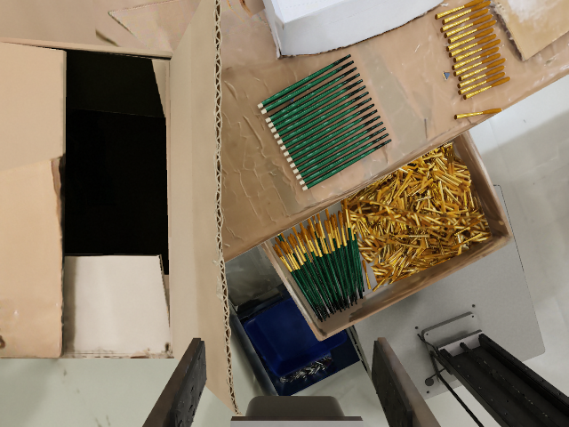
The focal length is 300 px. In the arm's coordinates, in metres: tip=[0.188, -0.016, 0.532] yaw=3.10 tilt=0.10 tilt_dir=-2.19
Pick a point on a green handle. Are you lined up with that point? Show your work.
Green handle: pixel (304, 81)
Going straight down, the gripper lands at: (273, 220)
Gap right in the image ≈ 0.036 m
Gap up in the image ≈ 0.213 m
Image right, in the arm's axes = (cos(yaw), sin(yaw)) = (cos(3.10), sin(3.10)) = (-0.999, 0.042)
Image up, in the arm's axes = (-sin(yaw), cos(yaw)) = (-0.042, -0.999)
Move = gap right × image right + gap up × image up = 0.036 × (-0.999, 0.042) + 0.213 × (-0.042, -0.999) = (-0.045, -0.211) m
Goal = tip + move = (0.188, -0.016) + (-0.045, -0.211) = (0.143, -0.227) m
Length of the move = √((-0.045)² + (-0.211)²) = 0.216 m
Lined up (within 0.02 m)? 0.216 ≥ 0.02, so no
